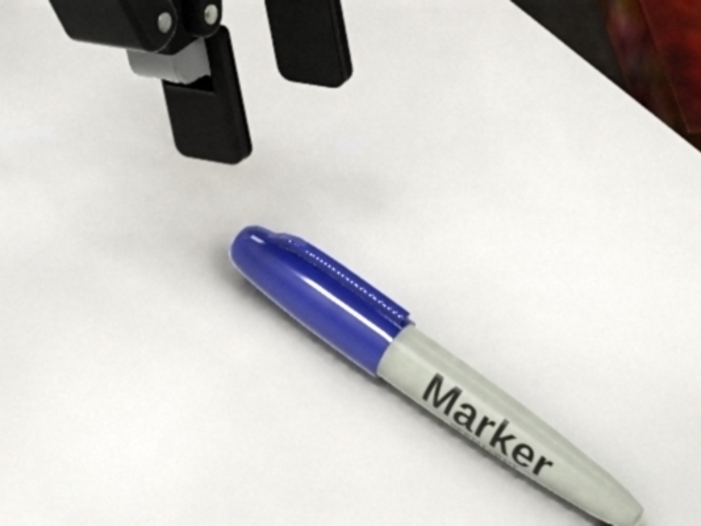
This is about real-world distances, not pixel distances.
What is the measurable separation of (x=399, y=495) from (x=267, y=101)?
0.151 meters

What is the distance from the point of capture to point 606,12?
81.95 inches

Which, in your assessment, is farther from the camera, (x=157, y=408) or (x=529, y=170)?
(x=529, y=170)

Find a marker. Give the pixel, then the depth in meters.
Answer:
(520, 438), 0.853 meters

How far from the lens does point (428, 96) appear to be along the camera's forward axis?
0.964m

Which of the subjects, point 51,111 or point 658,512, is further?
point 51,111

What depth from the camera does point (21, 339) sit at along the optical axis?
85.5cm

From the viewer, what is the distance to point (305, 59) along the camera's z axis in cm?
86.7

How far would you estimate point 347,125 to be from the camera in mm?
947

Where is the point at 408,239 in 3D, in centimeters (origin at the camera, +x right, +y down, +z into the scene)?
(1.6, -0.6, 91.7)

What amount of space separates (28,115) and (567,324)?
16.3 centimetres

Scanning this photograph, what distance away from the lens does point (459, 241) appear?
3.025 feet

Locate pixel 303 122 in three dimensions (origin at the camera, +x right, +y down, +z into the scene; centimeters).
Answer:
(-1.4, -4.1, 94.3)

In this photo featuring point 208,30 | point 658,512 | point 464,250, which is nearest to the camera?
point 208,30

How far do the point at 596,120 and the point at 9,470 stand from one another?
0.791 ft

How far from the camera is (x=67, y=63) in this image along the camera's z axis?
36.90 inches

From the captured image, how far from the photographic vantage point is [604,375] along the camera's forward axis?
897 millimetres

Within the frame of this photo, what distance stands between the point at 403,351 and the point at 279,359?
34 mm
